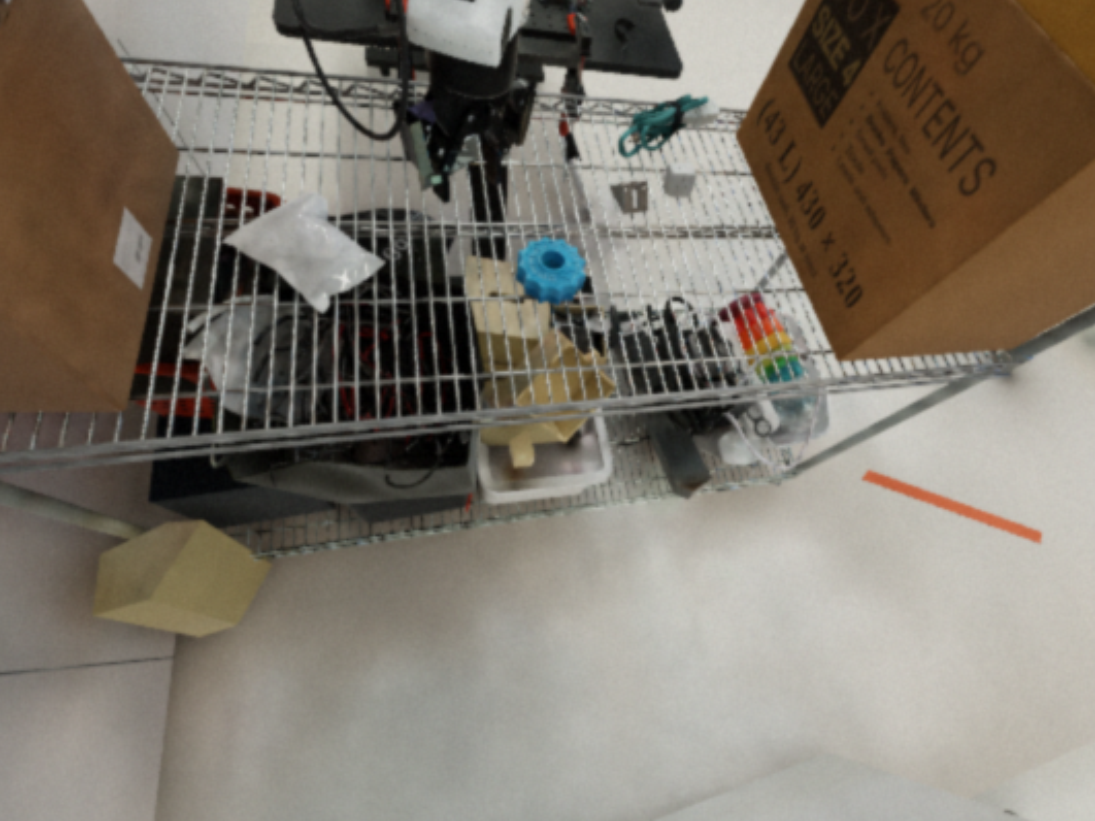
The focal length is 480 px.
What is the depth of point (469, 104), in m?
0.440
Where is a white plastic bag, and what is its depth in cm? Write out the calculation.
Position in the image: (320, 269)
Edges: (266, 212), (341, 292)
Apparent size = sqrt((341 - 266)**2 + (292 - 212)**2) = 110 px
Real size ~ 11.7 cm
Depth = focal length * real size / apparent size = 480 * 11.7 / 110 = 51.1 cm
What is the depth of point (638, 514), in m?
1.238
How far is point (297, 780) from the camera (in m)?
0.897
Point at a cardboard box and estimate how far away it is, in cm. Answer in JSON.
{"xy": [902, 137], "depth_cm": 52.2}
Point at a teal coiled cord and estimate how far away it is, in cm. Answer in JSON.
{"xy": [695, 116], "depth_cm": 74.5}
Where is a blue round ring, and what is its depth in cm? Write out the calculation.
Position in the image: (559, 265)
Edges: (517, 267), (585, 274)
Apparent size = sqrt((585 - 517)**2 + (274 - 267)**2) = 68 px
Real size ~ 8.0 cm
Depth = focal length * real size / apparent size = 480 * 8.0 / 68 = 56.5 cm
